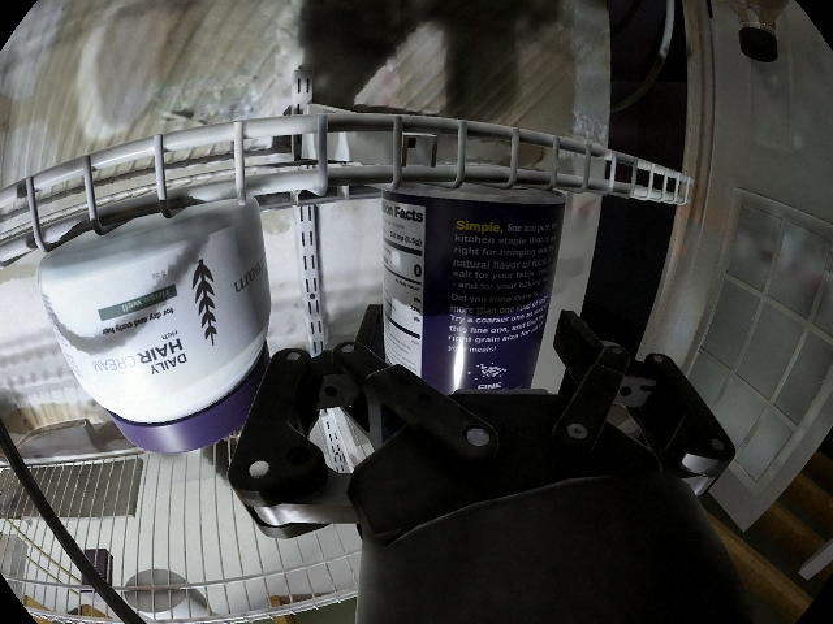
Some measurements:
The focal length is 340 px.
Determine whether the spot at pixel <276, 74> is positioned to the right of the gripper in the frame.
no

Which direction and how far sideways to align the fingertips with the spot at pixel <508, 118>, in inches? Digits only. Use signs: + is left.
-4.4

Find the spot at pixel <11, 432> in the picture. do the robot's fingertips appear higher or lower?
higher

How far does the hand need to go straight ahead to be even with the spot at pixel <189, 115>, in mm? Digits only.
195

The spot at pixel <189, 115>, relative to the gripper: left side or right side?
left

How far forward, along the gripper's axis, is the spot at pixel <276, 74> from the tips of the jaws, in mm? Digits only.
241

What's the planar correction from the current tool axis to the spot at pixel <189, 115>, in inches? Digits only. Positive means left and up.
(11.5, 6.2)

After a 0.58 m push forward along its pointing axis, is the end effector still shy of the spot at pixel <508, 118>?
no

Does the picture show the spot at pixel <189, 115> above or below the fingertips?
above

